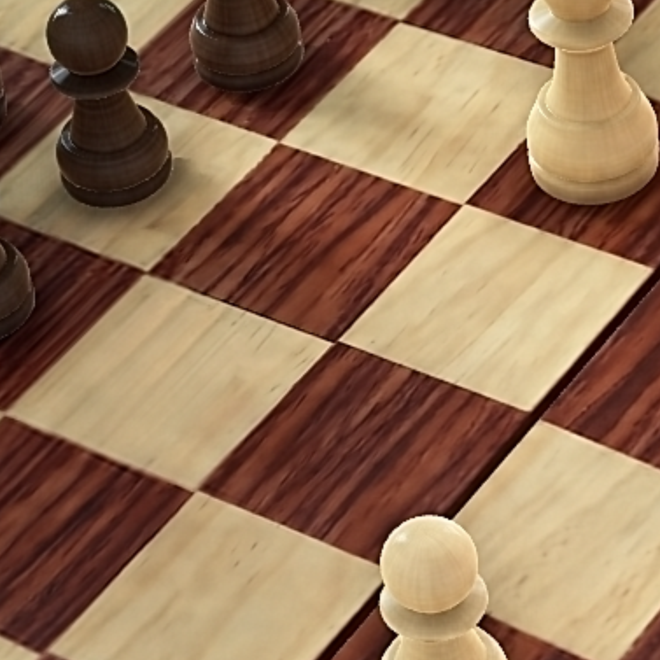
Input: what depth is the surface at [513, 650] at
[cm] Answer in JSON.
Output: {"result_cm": 38.6}
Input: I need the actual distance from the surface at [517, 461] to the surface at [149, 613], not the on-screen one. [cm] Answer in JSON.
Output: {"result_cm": 5.0}
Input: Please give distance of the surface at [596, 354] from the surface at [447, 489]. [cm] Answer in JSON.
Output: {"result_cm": 3.0}
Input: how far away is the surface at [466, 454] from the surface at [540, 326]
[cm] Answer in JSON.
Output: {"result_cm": 2.5}
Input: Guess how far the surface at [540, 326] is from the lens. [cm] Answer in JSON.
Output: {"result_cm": 42.5}
